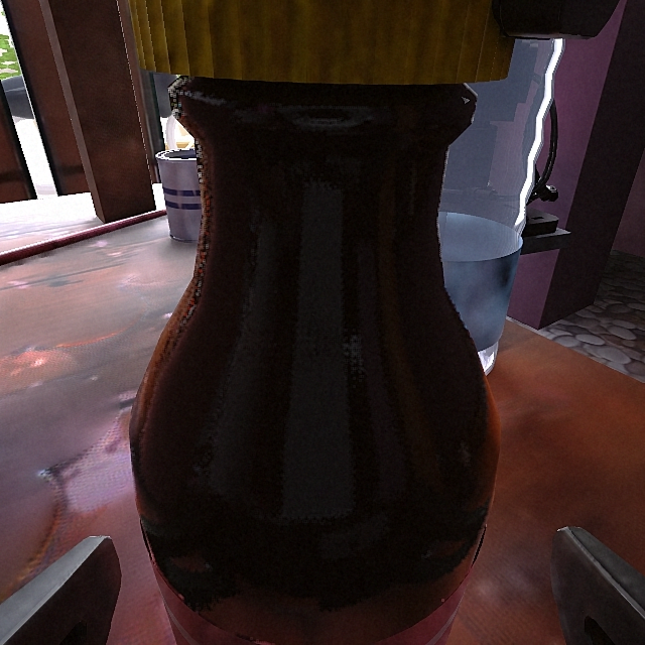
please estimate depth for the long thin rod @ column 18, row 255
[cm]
about 32.3 cm

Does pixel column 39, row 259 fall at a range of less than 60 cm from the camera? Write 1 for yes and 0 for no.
1

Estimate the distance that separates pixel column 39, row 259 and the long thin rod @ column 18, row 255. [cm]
about 1.3 cm

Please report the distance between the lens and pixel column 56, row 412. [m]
about 0.184 m

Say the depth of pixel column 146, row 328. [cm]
about 24.3 cm

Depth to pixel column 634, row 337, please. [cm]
about 158.7 cm

